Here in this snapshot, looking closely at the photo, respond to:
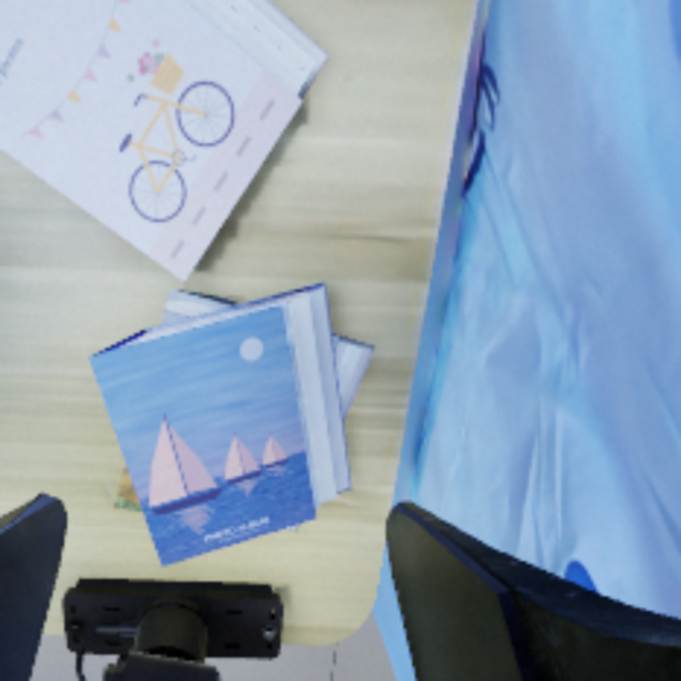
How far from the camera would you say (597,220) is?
0.983 ft

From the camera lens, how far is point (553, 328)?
1.142ft

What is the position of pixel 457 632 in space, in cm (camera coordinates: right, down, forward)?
(2.1, 5.6, 10.2)

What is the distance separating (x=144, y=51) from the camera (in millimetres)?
363

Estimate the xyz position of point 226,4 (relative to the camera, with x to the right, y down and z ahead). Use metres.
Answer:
(-0.078, -0.194, 0.383)

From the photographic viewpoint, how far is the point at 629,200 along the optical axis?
274 mm

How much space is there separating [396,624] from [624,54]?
458 mm

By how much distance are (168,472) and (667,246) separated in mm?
299

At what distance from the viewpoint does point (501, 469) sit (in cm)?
38.1

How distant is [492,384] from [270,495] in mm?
174

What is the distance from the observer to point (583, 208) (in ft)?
1.027

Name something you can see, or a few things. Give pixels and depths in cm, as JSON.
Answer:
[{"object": "purple blue photo album", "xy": [235, 393], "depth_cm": 38.3}]

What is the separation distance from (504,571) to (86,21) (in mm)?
385

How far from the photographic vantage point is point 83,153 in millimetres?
356

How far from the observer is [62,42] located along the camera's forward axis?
349mm
